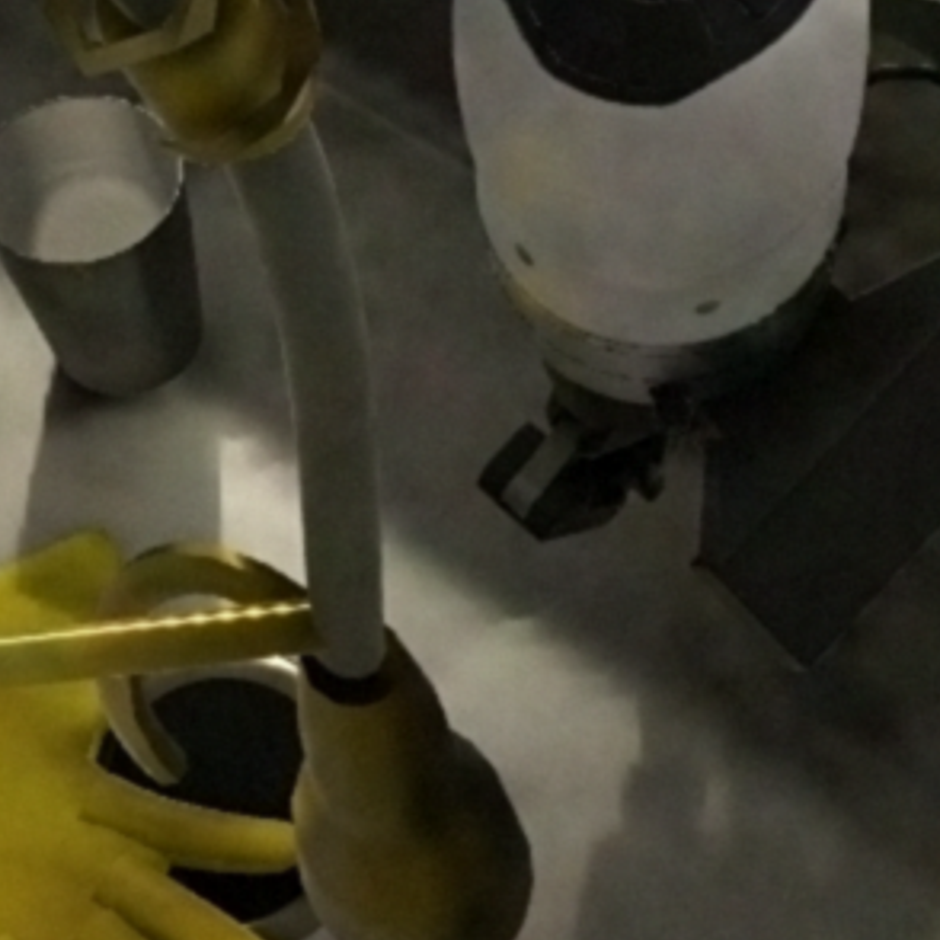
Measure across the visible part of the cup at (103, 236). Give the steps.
Actual size ≈ 10.6 cm
Endpoints: (38, 105), (174, 377)
Apparent size = √((174 - 38)² + (377 - 105)²) = 304 px
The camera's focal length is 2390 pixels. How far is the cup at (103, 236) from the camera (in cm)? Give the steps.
Distance from the camera = focal length × actual size / apparent size = 2390 × 10.6 / 304 = 83.3 cm
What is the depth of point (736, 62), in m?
0.443
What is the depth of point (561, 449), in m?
0.680
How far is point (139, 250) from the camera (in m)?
0.771
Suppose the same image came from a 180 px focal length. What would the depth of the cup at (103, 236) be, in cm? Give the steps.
Distance from the camera = focal length × actual size / apparent size = 180 × 10.6 / 304 = 6.3 cm
